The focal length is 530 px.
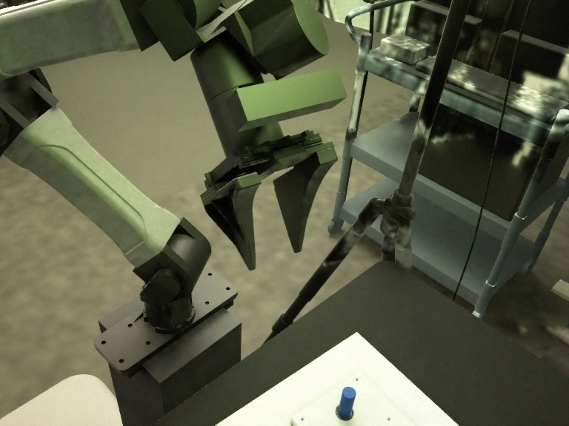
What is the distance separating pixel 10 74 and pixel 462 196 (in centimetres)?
133.5

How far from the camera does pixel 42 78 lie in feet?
1.93

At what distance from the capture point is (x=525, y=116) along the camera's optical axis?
1339mm

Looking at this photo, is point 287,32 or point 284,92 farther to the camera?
point 287,32

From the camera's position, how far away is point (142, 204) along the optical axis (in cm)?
62.0

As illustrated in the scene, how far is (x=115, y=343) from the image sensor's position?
0.68 metres

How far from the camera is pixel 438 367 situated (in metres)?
0.70

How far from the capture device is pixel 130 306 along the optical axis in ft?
2.47

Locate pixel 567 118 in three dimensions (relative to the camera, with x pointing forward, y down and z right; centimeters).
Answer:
(124.3, -22.2, 66.5)

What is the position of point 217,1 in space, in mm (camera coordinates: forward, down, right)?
(473, -189, -60)

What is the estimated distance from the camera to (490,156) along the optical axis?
1.46 meters

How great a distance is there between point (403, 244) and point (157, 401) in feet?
1.41

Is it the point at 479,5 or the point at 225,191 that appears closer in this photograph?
the point at 225,191

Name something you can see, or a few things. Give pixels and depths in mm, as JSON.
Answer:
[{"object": "blue upright peg", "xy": [347, 398], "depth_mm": 595}, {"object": "light stand", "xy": [398, 214], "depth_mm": 815}]

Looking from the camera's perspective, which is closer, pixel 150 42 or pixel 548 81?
pixel 150 42

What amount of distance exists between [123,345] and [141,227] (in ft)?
0.58

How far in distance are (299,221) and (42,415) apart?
0.96 m

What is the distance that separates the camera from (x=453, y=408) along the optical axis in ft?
2.15
